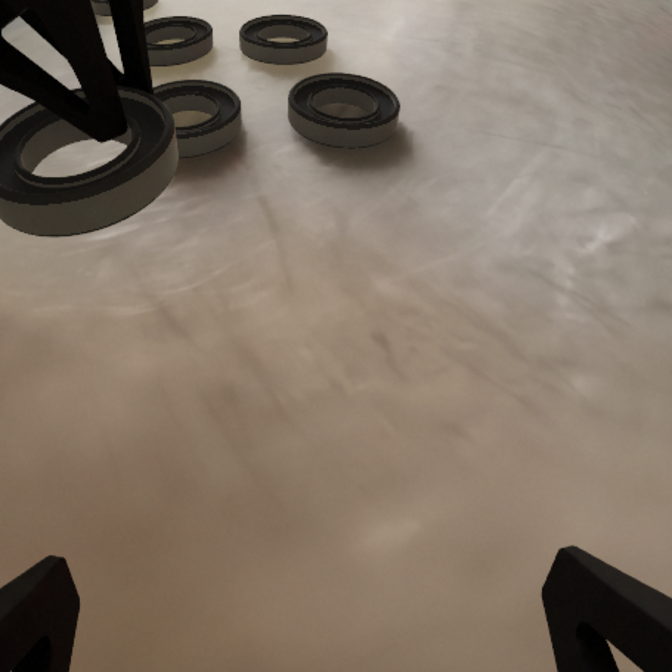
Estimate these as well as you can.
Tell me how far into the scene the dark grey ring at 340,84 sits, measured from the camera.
0.339 m
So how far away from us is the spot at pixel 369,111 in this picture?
0.343 m
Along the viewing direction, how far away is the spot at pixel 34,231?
0.152 m
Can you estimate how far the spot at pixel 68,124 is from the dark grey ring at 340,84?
0.214 m
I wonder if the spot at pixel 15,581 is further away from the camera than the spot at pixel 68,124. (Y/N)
N
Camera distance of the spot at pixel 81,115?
0.167 m
